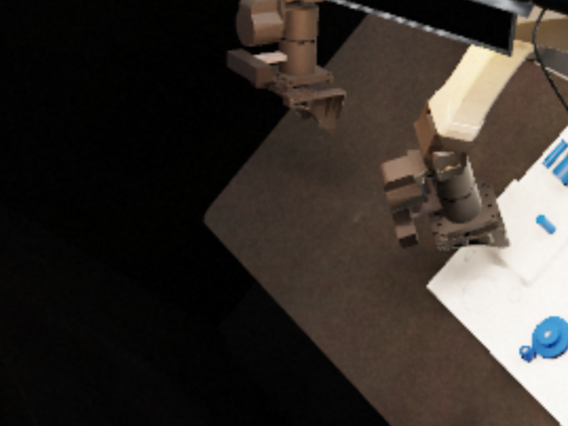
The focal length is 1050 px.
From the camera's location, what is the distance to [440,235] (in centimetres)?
148.3

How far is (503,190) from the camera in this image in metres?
1.65

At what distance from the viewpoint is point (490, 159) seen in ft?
5.58

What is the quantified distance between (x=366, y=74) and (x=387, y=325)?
0.55 meters

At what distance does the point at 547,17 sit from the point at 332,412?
1.65 metres

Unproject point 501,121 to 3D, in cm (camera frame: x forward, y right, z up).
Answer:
(172.4, 36.2, 15.2)

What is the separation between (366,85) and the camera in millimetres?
1986

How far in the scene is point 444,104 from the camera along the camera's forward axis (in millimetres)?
1324

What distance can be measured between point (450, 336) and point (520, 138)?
1.134ft

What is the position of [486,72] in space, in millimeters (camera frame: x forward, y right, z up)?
(1266, 248, 172)

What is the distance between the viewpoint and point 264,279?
191.6 cm

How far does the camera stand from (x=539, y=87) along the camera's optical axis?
170.4 cm

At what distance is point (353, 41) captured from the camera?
2073 mm

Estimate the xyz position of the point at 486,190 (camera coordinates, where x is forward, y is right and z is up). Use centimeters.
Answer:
(150.8, 29.4, 3.2)

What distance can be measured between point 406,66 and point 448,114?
0.64 meters

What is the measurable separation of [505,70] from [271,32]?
0.40 metres

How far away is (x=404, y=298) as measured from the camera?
5.531 feet

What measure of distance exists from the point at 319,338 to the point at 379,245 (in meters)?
0.18
